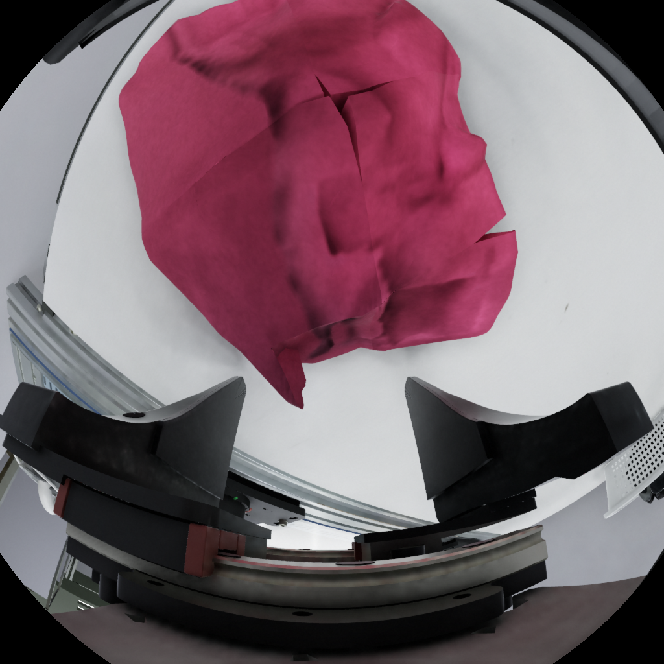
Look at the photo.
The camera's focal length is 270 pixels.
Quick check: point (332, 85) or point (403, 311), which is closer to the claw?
point (403, 311)
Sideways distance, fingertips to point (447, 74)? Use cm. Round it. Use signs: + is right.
4
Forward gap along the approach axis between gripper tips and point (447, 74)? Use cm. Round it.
2
